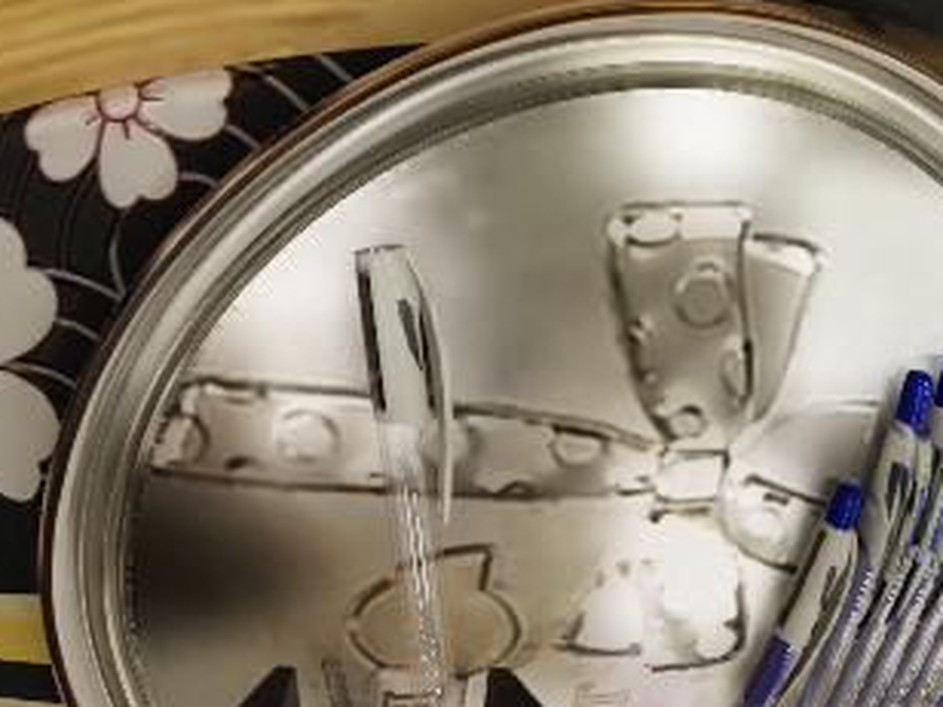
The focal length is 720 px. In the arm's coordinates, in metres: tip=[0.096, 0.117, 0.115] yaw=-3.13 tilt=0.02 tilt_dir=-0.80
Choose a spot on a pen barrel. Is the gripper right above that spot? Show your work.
Pen barrel: pixel (387, 270)
Going straight down, the gripper lands at: (395, 574)
Error right in the picture ≈ -0.001 m
Error up in the picture ≈ 0.060 m
Picture right, in the arm's axes = (cos(yaw), sin(yaw)) = (cos(-3.13), sin(-3.13)) = (-1.000, -0.012)
Picture up, in the arm's axes = (-sin(yaw), cos(yaw)) = (0.012, -1.000)
Move = error right * picture right + error up * picture up = -0.001 * (-1.000, -0.012) + 0.060 * (0.012, -1.000) = (0.002, -0.060) m
Target = tip + move = (0.096, 0.117) + (0.002, -0.060) = (0.098, 0.057) m
Distance to move = sqrt(0.002^2 + (-0.060)^2) = 0.060 m
Lined up (within 0.02 m)? 0.060 >= 0.02, so no
